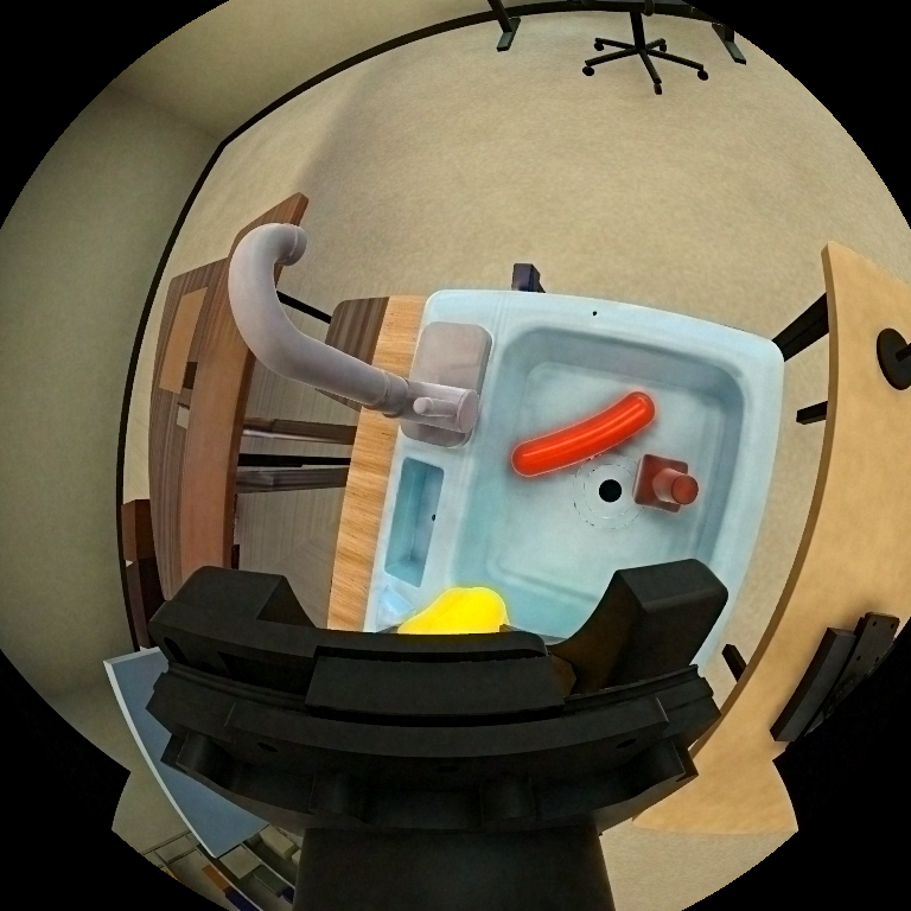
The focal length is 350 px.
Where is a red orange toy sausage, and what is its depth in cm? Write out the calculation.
Pixel: (586, 440)
Opposite edges: (578, 423), (593, 455)
Span in the image = sqrt((593 - 578)**2 + (455 - 423)**2) = 35 px
Real span ~ 2.5 cm
Depth = focal length * real span / span in the image = 350 * 2.5 / 35 = 25.0 cm
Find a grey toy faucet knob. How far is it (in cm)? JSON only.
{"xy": [429, 409], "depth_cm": 16.0}
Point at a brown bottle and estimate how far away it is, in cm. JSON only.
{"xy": [661, 488], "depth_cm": 16.3}
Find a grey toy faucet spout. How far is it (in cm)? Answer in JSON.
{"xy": [263, 322], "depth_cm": 11.2}
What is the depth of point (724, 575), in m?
0.166
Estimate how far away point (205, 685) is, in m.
0.034
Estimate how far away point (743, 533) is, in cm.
16.3
